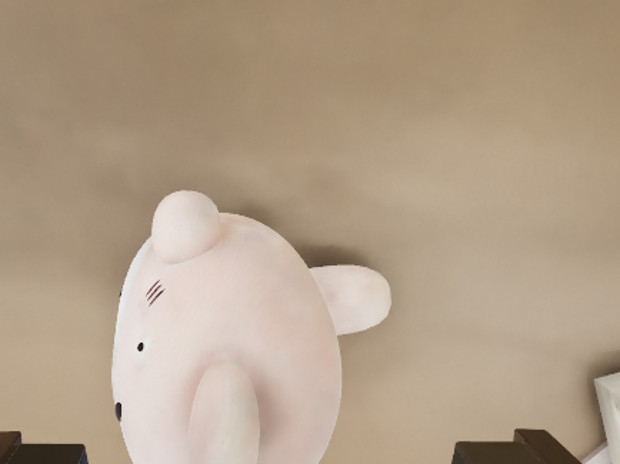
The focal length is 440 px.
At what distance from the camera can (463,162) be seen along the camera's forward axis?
0.616ft

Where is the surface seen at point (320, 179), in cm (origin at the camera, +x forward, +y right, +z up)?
(17.9, 0.3, 2.1)

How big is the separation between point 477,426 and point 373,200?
0.375 ft

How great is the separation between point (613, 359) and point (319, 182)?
0.151 meters

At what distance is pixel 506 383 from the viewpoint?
21.4 cm

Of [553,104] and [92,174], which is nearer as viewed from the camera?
[92,174]

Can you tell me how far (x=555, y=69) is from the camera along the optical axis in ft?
0.611

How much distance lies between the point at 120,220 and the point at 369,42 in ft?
0.389

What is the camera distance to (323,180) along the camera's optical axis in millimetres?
179

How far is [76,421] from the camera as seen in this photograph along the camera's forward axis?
182 millimetres

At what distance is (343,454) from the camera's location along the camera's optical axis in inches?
8.20

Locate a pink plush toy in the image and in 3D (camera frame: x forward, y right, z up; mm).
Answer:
(247, 321), at (105, -16, -21)

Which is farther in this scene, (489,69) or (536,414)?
(536,414)

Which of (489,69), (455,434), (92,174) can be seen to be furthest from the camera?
(455,434)

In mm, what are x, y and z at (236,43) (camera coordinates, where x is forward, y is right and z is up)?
(162, -29, 71)

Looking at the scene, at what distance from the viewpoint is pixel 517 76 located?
0.604 ft

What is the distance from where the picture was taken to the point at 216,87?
164 millimetres

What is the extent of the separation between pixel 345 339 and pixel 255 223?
79 millimetres
